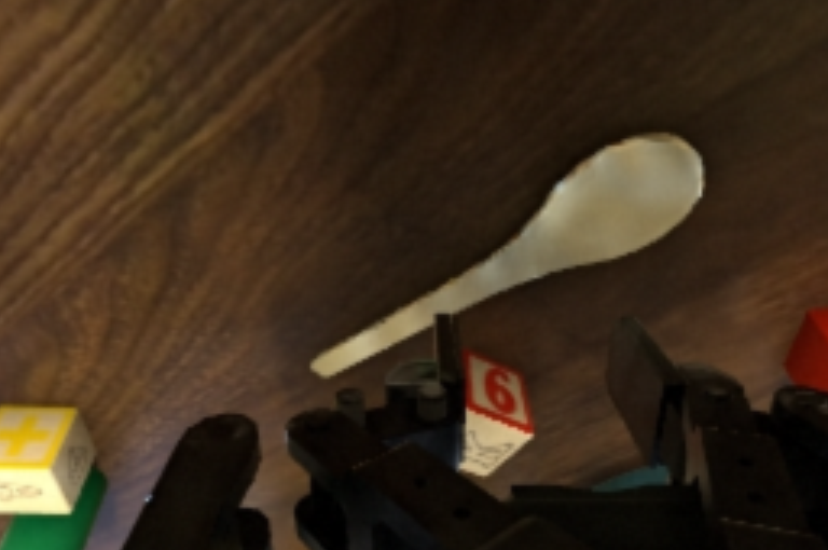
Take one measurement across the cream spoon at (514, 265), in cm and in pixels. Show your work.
Actual span ≈ 12.6 cm
Edges: (361, 361), (696, 152)
Span in the image = sqrt((696 - 361)^2 + (361 - 152)^2) = 395 px
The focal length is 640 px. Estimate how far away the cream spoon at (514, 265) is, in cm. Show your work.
Distance = focal length * actual span / span in the image = 640 * 12.6 / 395 = 20.4 cm
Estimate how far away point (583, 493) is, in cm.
10.4
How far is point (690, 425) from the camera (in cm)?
11.9
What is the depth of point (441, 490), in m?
0.094
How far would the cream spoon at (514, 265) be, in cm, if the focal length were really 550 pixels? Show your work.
Distance = focal length * actual span / span in the image = 550 * 12.6 / 395 = 17.5 cm
